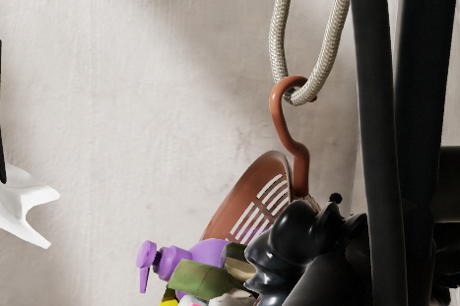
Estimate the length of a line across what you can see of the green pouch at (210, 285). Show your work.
Real size ≈ 2.7 cm
Edge pixels: (207, 301), (216, 266)
Apparent size = √((216 - 207)² + (301 - 266)²) = 36 px
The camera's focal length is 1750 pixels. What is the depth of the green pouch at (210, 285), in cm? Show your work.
Depth = focal length × real size / apparent size = 1750 × 2.7 / 36 = 131.2 cm
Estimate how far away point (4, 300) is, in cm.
148.8
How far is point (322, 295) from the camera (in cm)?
76.0
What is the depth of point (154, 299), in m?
1.484
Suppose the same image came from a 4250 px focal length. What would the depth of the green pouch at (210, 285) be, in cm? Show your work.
Depth = focal length × real size / apparent size = 4250 × 2.7 / 36 = 318.8 cm
